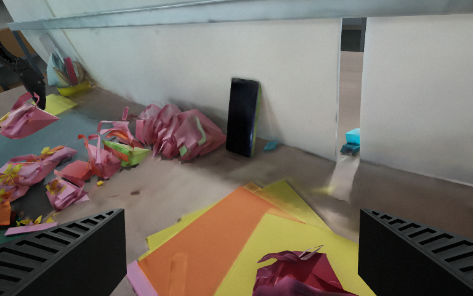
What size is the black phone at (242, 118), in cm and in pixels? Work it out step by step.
Physical size ≈ 15.7 cm
Edges: (238, 154), (247, 79)
Apparent size = √((247 - 238)² + (154 - 79)²) = 76 px
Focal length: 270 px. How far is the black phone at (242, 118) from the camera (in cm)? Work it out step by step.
Depth = focal length · physical size / apparent size = 270 · 15.7 / 76 = 55.8 cm
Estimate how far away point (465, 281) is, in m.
0.06
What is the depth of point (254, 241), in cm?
39.1
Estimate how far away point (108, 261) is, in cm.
9.4
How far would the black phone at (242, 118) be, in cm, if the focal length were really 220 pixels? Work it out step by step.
Depth = focal length · physical size / apparent size = 220 · 15.7 / 76 = 45.4 cm
